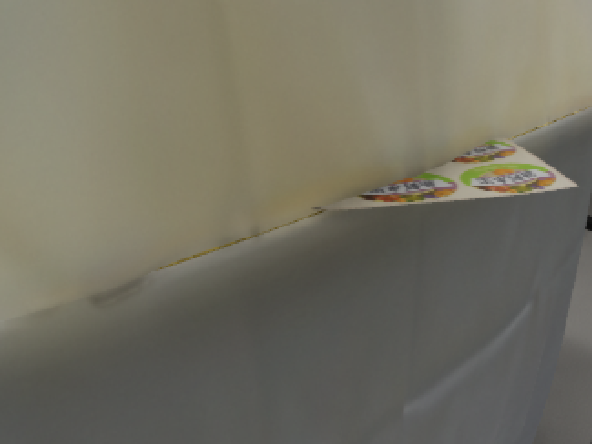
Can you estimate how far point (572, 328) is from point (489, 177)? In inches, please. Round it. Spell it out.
Forty-seven inches.
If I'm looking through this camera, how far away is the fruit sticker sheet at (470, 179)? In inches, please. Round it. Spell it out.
Twelve inches.
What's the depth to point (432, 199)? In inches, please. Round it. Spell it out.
Eleven inches.
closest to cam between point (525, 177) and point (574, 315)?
Point (525, 177).
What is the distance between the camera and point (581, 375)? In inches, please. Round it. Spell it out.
Forty-two inches.
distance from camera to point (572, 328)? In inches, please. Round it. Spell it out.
Forty-nine inches.
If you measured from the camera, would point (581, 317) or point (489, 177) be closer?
Point (489, 177).
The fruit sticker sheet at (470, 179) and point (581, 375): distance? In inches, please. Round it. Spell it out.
Forty-two inches.
